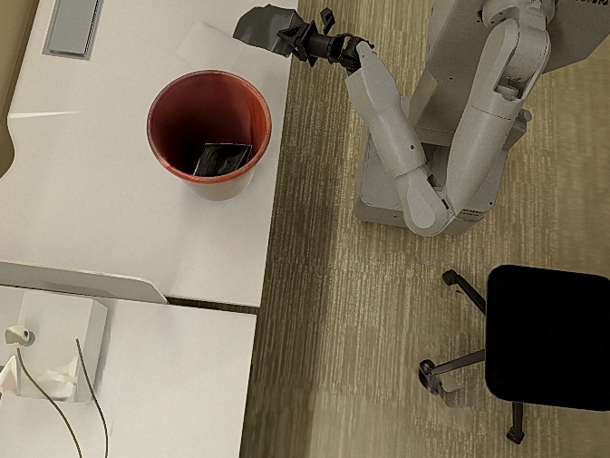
**Question:** Which is closer to the camera if you compare the grey cable flap lid at column 80, row 13 and the dark grey crumpled sheet at column 269, row 21?
**Answer:** The dark grey crumpled sheet is nearer the lens.

**Question:** Of the swivel chair at column 576, row 325 and the spot at pixel column 390, row 212, is the latter farther from the camera?
**Answer:** Yes.

**Question:** Check whether the distance from the camera to the red wastebasket at column 172, row 142 is below 13 feet.
**Answer:** Yes.

**Question:** Distance of the spot at pixel column 390, row 111 from the lens?
**Answer:** That's 4.7 feet.

**Question:** How far from the camera would you say the spot at pixel column 99, row 316 is?
**Answer:** I'd estimate 4.9 feet.

**Question:** Which of the spot at pixel column 578, row 274 and the spot at pixel column 515, row 95 is the camera farther from?
**Answer:** The spot at pixel column 578, row 274.

